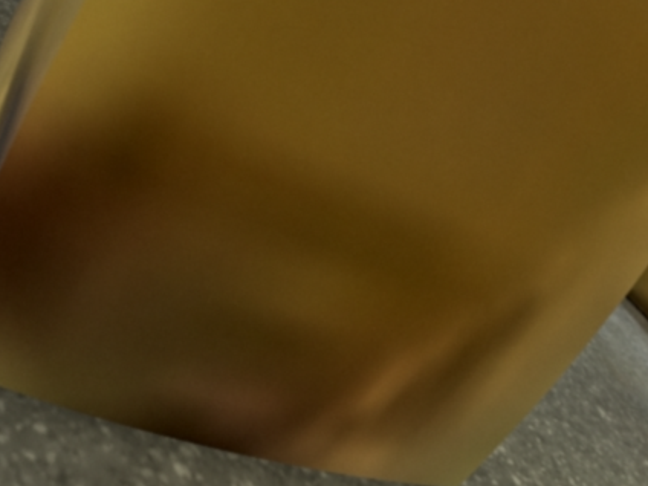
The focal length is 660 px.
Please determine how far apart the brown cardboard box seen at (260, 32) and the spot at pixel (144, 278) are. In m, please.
Close to 0.093m.
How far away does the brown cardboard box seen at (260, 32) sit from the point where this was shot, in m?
Roughly 0.188m.
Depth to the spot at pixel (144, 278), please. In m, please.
It's about 0.223m away.
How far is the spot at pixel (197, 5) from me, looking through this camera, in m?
The camera is 0.178m from the spot at pixel (197, 5).
